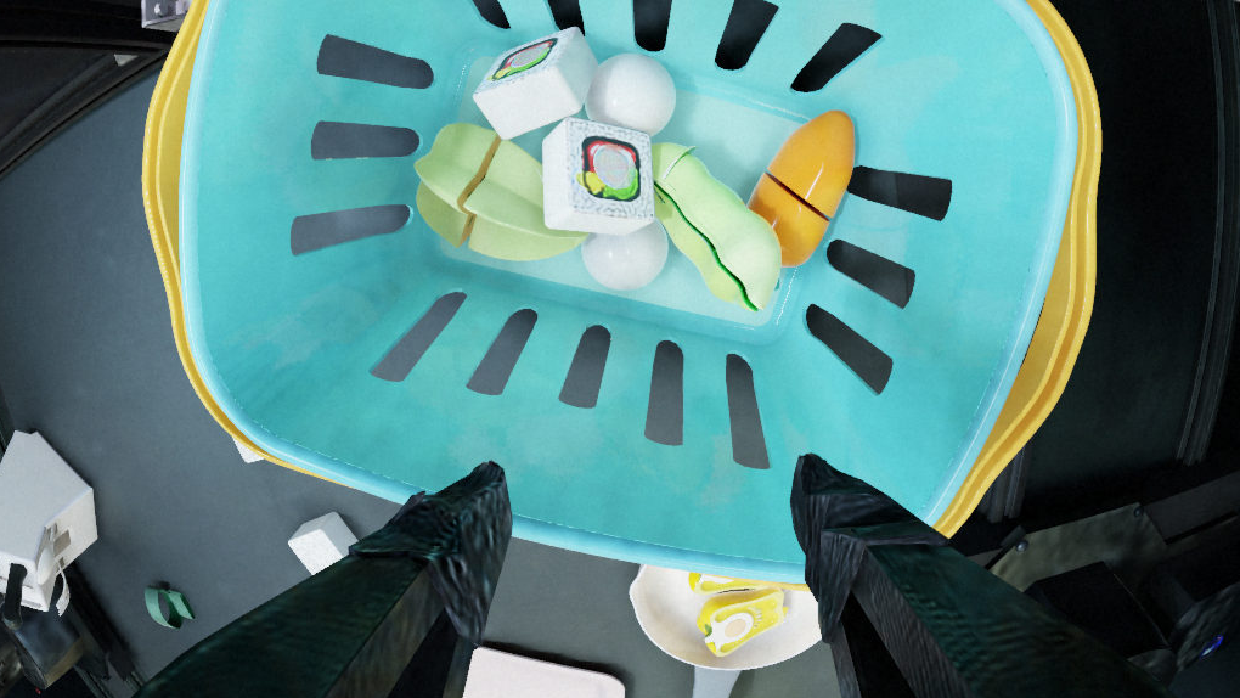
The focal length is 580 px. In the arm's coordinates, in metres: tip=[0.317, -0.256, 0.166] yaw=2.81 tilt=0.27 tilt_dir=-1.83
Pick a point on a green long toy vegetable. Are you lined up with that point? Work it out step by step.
Green long toy vegetable: pixel (704, 263)
Going straight down, the gripper lands at: (662, 269)
Gap right in the image ≈ 0.016 m
Gap up in the image ≈ 0.011 m
Image right, in the arm's axes = (cos(yaw), sin(yaw)) = (cos(2.81), sin(2.81)) = (-0.946, 0.326)
Image up, in the arm's axes = (-sin(yaw), cos(yaw)) = (-0.326, -0.946)
Move = gap right × image right + gap up × image up = 0.016 × (-0.946, 0.326) + 0.011 × (-0.326, -0.946) = (-0.019, -0.005) m
New position = tip + move = (0.317, -0.256) + (-0.019, -0.005) = (0.298, -0.261) m
Distance to move = √((-0.019)² + (-0.005)²) = 0.01965 m
Lined up (within 0.02 m)? 0.01965 < 0.02, so yes
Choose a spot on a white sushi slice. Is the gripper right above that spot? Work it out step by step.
White sushi slice: pixel (547, 74)
Going straight down, the gripper lands at: (662, 269)
Gap right in the image ≈ -0.038 m
Gap up in the image ≈ 0.081 m
Image right, in the arm's axes = (cos(yaw), sin(yaw)) = (cos(2.81), sin(2.81)) = (-0.946, 0.326)
Image up, in the arm's axes = (-sin(yaw), cos(yaw)) = (-0.326, -0.946)
Move = gap right × image right + gap up × image up = -0.038 × (-0.946, 0.326) + 0.081 × (-0.326, -0.946) = (0.010, -0.089) m
New position = tip + move = (0.317, -0.256) + (0.010, -0.089) = (0.327, -0.345) m
Distance to move = √(0.010² + (-0.089)²) = 0.090 m
Lined up (within 0.02 m)? 0.090 ≥ 0.02, so no
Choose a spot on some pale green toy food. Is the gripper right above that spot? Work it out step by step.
Pale green toy food: pixel (506, 192)
Going straight down, the gripper lands at: (662, 269)
Gap right in the image ≈ -0.060 m
Gap up in the image ≈ 0.038 m
Image right, in the arm's axes = (cos(yaw), sin(yaw)) = (cos(2.81), sin(2.81)) = (-0.946, 0.326)
Image up, in the arm's axes = (-sin(yaw), cos(yaw)) = (-0.326, -0.946)
Move = gap right × image right + gap up × image up = -0.060 × (-0.946, 0.326) + 0.038 × (-0.326, -0.946) = (0.044, -0.056) m
New position = tip + move = (0.317, -0.256) + (0.044, -0.056) = (0.361, -0.312) m
Distance to move = √(0.044² + (-0.056)²) = 0.071 m
Lined up (within 0.02 m)? 0.071 ≥ 0.02, so no
